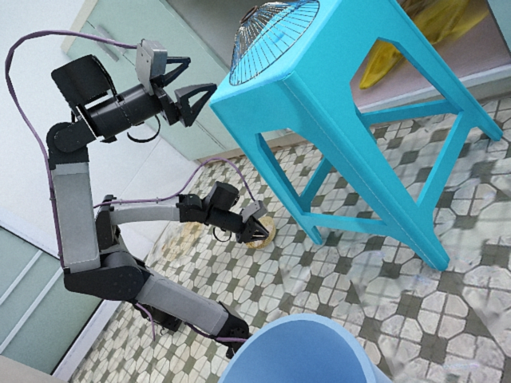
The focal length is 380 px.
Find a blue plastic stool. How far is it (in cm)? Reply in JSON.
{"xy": [321, 85], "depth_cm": 57.0}
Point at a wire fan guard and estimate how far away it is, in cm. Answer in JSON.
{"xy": [248, 17], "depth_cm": 63.8}
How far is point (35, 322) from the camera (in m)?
1.41
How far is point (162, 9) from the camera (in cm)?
108.7
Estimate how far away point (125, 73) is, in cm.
147.8
